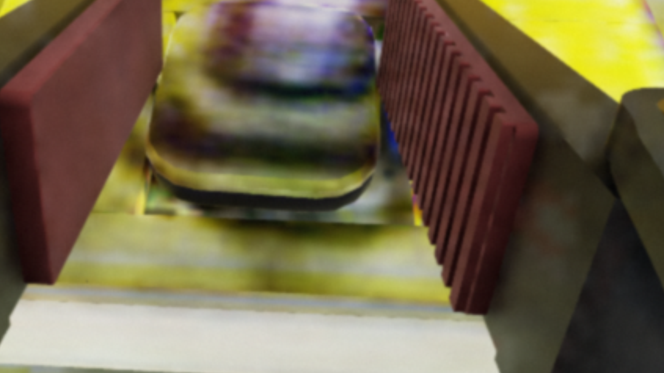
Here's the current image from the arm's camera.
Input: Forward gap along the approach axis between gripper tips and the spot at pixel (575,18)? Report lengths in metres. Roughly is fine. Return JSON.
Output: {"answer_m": 0.02}
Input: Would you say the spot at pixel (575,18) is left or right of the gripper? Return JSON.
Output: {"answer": "right"}
